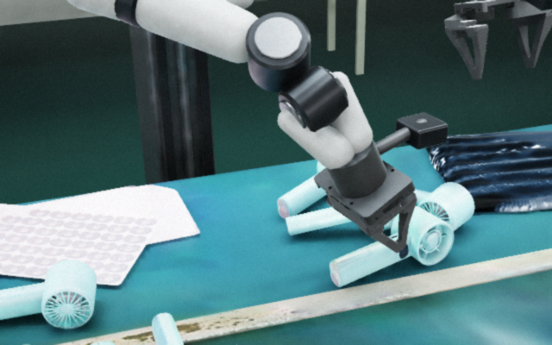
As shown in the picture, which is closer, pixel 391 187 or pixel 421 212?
pixel 391 187

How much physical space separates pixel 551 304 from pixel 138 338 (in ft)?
1.438

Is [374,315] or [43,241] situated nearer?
[374,315]

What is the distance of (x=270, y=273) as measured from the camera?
0.919 meters

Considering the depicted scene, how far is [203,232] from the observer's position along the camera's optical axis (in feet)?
3.300

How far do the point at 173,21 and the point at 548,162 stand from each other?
598 millimetres

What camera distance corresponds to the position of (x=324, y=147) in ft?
2.612

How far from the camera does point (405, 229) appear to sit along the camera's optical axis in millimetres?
876

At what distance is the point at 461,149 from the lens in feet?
3.827

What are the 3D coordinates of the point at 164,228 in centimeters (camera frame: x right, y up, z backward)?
(-14.1, -7.1, -100.8)

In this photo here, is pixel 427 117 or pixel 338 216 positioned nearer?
pixel 427 117

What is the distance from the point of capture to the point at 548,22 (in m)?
1.073

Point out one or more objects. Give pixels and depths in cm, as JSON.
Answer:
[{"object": "beige worn rail", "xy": [523, 266], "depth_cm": 91.7}, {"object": "white sticker sheet", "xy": [171, 199], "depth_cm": 107.7}, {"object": "handheld fan", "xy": [374, 257], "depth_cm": 89.3}, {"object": "light blue fan", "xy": [72, 304], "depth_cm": 81.8}]

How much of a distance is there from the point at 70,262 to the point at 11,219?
8.88 inches

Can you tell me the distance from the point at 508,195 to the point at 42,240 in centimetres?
59.6

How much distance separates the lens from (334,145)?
79.6 centimetres

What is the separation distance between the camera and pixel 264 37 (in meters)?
0.776

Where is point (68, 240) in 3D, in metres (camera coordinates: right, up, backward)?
(-0.256, -0.083, -0.985)
